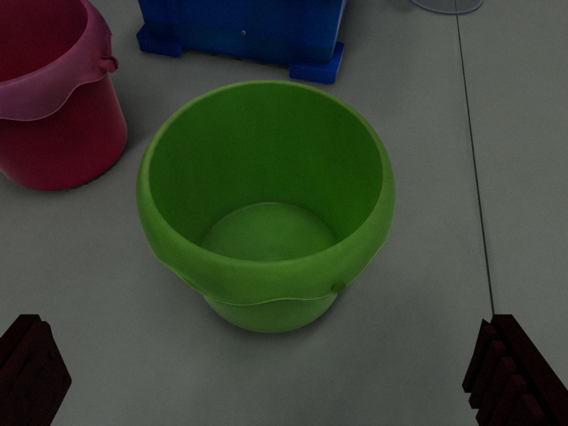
| the green bucket at column 271, row 228 z-depth | 272 mm |
| depth at the spot at column 173, row 153 | 201 mm |
| farther target (the spot at column 49, row 68, the spot at column 501, row 263) | the spot at column 501, row 263 |
| the spot at column 72, row 151 z-depth | 265 mm |
| the spot at column 350, row 196 camera distance | 228 mm |
| camera proximity the spot at column 207, row 282 vs the spot at column 515, row 326 | the spot at column 515, row 326 |
| the green bucket at column 271, row 228 → the spot at column 72, row 151 length | 140 mm |
